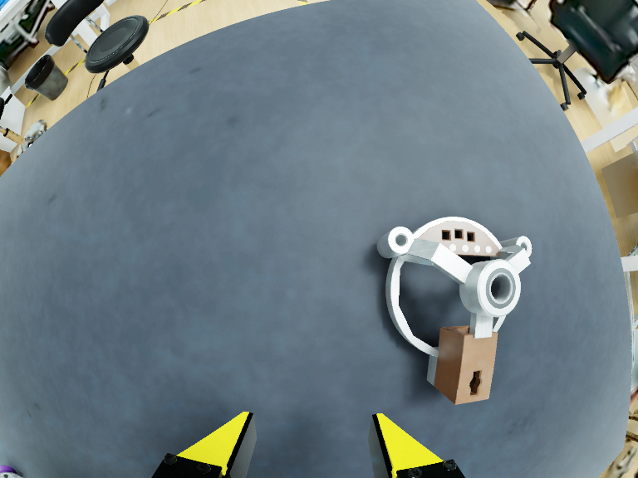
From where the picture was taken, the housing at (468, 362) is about 0.129 m away.
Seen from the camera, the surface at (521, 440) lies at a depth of 0.160 m.
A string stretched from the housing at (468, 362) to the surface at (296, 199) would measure 0.150 m.
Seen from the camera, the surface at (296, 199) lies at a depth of 0.190 m.
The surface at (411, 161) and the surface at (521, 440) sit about 0.273 m from each other.
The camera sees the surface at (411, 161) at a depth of 0.196 m.
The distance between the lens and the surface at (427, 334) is 0.177 m.
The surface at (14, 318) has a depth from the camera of 0.170 m.
